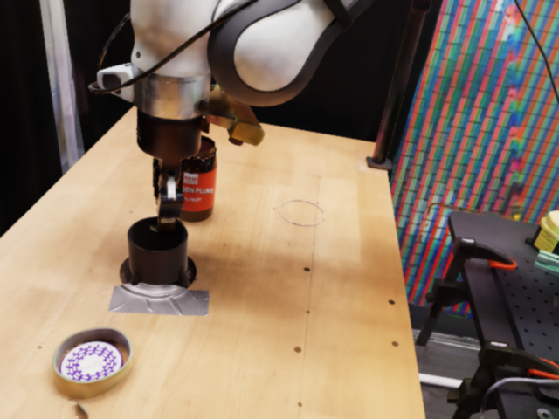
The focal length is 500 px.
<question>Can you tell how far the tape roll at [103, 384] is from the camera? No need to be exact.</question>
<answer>52 cm</answer>
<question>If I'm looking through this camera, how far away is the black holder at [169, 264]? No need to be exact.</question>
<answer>66 cm</answer>
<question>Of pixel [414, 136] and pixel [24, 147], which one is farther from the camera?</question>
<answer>Pixel [414, 136]</answer>
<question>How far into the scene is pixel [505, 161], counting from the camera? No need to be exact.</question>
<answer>145 cm</answer>
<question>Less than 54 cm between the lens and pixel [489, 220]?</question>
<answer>No</answer>
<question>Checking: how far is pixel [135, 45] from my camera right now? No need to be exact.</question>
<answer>53 cm</answer>
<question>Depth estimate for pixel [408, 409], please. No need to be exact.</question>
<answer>57 cm</answer>
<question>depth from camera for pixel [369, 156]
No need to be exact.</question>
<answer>112 cm</answer>
